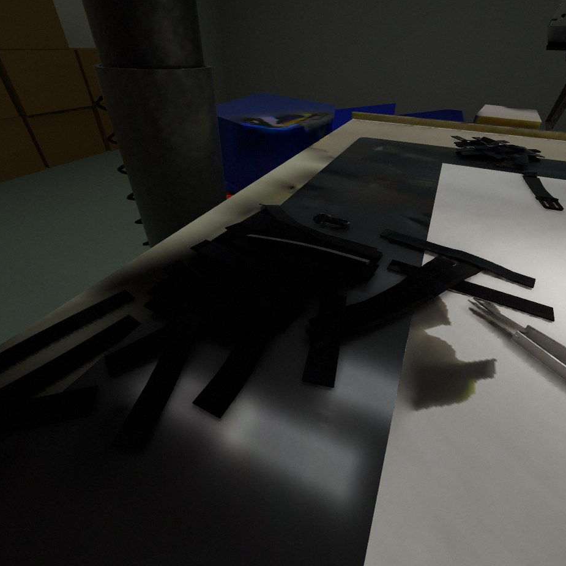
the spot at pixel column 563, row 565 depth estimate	4 inches.
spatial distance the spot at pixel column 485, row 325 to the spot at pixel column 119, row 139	20 inches.
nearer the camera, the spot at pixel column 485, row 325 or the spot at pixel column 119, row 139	The spot at pixel column 485, row 325.
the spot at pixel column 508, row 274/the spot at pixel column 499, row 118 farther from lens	The spot at pixel column 499, row 118.
